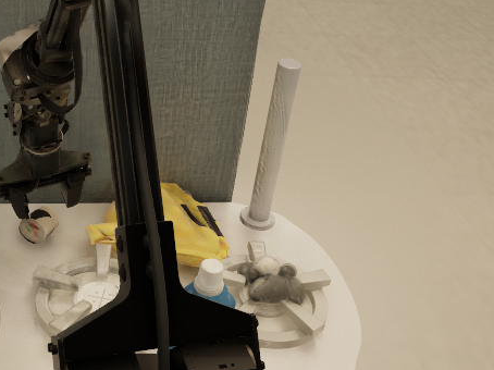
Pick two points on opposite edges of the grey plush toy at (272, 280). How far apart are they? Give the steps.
Actual size ~ 5.8 cm
Endpoints: (244, 278), (301, 282)
Size in pixels = sqrt((301 - 244)**2 + (282 - 278)**2) = 57 px
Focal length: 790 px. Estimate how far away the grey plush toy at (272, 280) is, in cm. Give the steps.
Depth = focal length * actual size / size in pixels = 790 * 5.8 / 57 = 80.4 cm
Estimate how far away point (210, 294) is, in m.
0.659
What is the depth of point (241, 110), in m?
0.883
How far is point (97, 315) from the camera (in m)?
0.378
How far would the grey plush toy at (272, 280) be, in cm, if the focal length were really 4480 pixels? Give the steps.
Depth = focal length * actual size / size in pixels = 4480 * 5.8 / 57 = 455.9 cm
